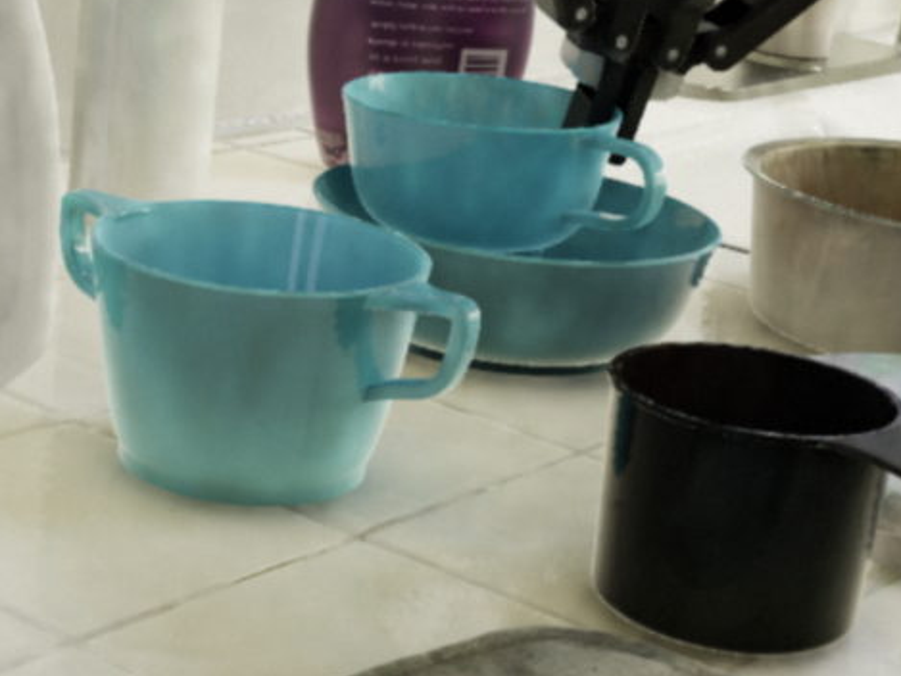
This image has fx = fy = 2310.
Query: Is the large teal cup at (281,402)'s width under 0.15 m?
Result: Yes.
Query: Need the farther of the large teal cup at (281,402) and the teal cup at (506,131) from the camera. Tell me briefly.
Result: the teal cup
Query: distance camera the black measuring cup at (746,523)
Tell me briefly.
Result: 0.570 m or so.
